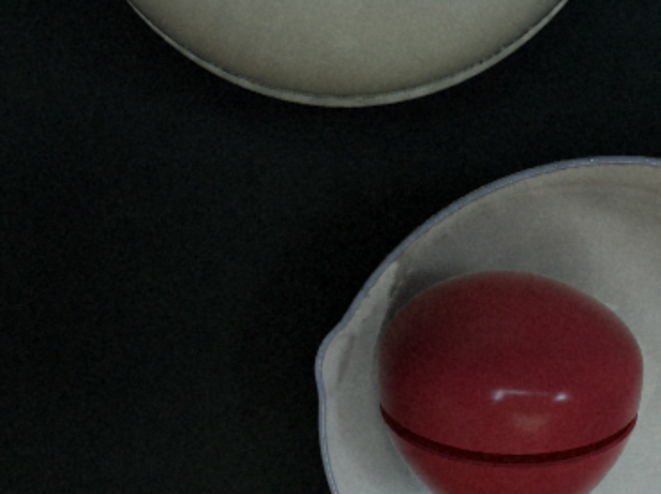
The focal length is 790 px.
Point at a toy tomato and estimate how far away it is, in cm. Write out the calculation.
Pixel: (472, 364)
Edge pixels: (376, 361), (643, 361)
Size in pixels = 643 - 376 = 267 px
Actual size ~ 5.1 cm
Distance from the camera = focal length * actual size / size in pixels = 790 * 5.1 / 267 = 15.1 cm
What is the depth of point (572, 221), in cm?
18.2
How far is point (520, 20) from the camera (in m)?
0.149
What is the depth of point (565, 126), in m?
0.191
